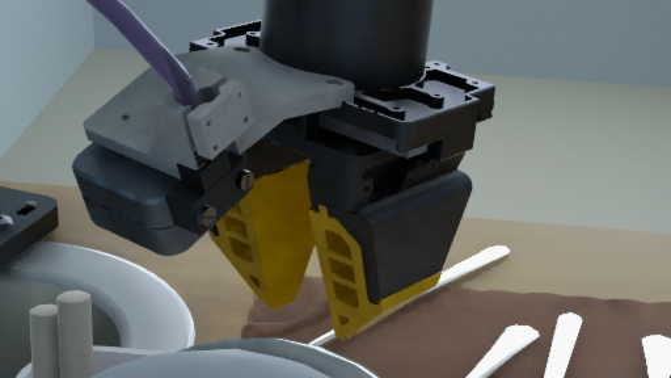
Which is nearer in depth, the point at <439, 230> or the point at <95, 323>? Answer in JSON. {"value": "point at <439, 230>"}
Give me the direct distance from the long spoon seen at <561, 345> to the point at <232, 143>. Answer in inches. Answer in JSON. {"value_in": 7.8}
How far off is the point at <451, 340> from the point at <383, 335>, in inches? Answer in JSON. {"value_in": 1.1}
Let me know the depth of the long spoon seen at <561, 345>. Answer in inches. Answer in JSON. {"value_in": 23.7}
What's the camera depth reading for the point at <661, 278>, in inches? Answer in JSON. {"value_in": 26.2}
